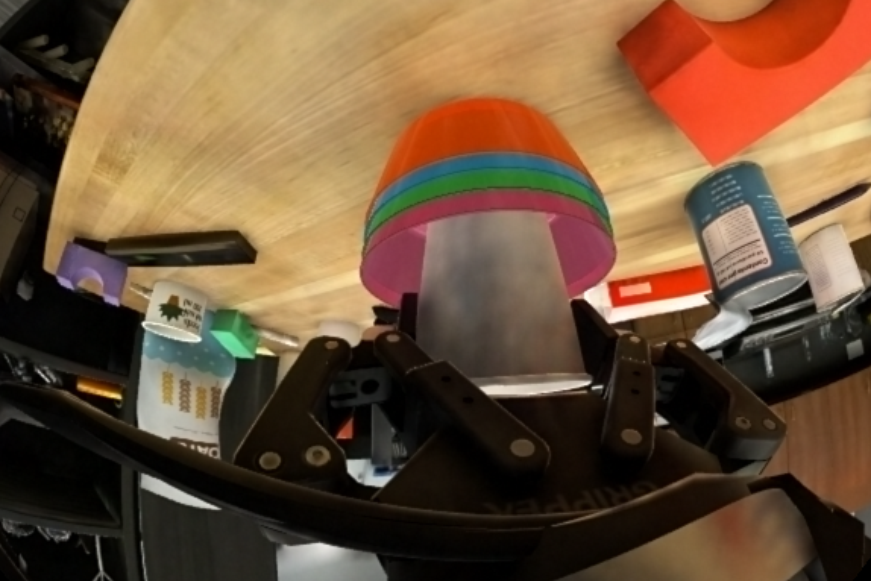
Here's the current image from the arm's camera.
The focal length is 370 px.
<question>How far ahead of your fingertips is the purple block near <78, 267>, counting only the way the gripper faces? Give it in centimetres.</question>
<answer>Approximately 8.6 centimetres.</answer>
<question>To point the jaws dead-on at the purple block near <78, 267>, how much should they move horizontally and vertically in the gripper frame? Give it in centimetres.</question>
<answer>It's 37.5 centimetres left and 1.6 centimetres down.</answer>
